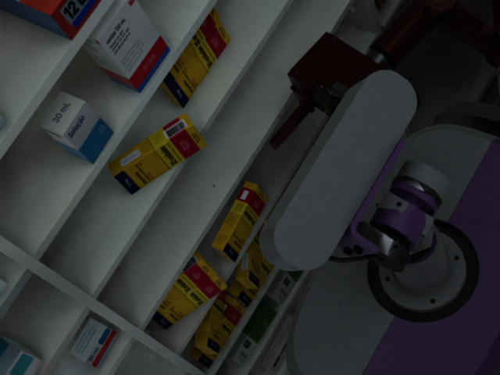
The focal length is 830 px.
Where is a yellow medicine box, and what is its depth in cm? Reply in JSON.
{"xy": [147, 151], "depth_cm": 104.6}
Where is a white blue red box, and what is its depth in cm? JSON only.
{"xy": [99, 348], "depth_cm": 113.8}
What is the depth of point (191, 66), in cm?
109.9
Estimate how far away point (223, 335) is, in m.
1.416
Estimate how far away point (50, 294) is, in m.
1.067
